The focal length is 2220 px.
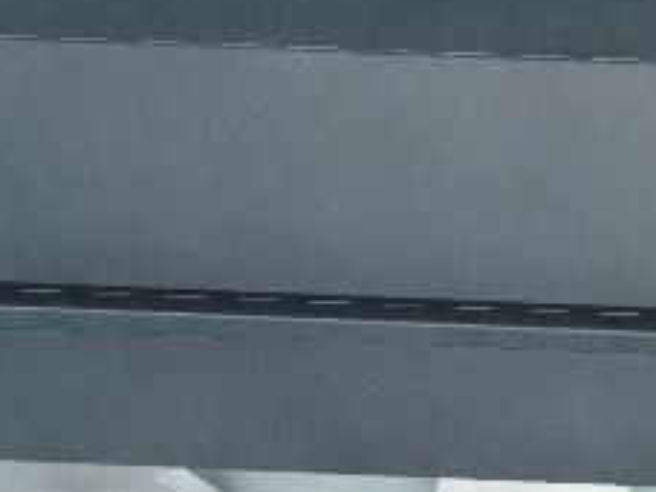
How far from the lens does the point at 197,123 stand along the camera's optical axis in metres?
0.076

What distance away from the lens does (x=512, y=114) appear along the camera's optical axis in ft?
0.247

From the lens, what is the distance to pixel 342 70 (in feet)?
0.244

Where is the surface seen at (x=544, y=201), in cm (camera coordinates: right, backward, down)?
(0.7, -7.7, -0.2)

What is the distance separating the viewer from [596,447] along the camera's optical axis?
0.273 ft

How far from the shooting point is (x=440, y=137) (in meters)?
0.076

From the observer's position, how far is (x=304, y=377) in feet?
0.267

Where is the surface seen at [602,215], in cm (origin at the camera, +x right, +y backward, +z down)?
(1.0, -7.7, -0.1)

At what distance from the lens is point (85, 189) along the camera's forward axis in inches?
3.03

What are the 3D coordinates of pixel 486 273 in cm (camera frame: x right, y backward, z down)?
(0.6, -7.9, 0.1)

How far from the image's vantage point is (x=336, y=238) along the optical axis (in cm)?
7.8

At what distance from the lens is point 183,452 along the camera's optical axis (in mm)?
84

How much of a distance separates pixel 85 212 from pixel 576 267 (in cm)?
1.7
